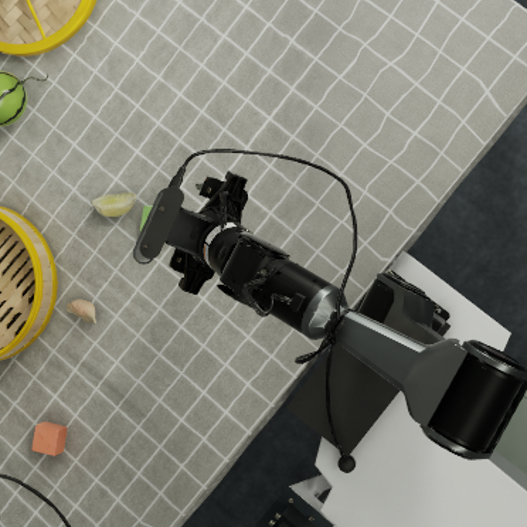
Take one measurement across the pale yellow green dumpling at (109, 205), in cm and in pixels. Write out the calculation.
True size ≈ 5.2 cm
Endpoints: (95, 207), (134, 203)
Size in pixels = √((134 − 95)² + (207 − 203)²) = 39 px
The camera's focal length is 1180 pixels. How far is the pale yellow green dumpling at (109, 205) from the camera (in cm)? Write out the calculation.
Distance from the camera = focal length × true size / size in pixels = 1180 × 5.2 / 39 = 157.3 cm
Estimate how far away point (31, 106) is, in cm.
162.3
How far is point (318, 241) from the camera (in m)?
1.50
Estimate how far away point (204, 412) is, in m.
1.54
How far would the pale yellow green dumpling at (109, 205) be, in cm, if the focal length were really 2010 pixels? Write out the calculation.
Distance from the camera = focal length × true size / size in pixels = 2010 × 5.2 / 39 = 268.0 cm
